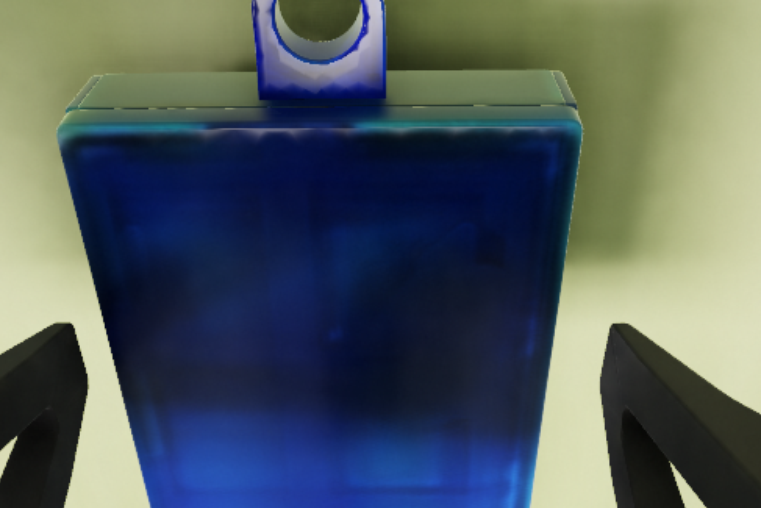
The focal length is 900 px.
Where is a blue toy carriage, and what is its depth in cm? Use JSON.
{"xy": [285, 483], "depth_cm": 16.8}
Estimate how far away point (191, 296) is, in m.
0.14
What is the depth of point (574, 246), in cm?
18.7
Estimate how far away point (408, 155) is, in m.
0.13
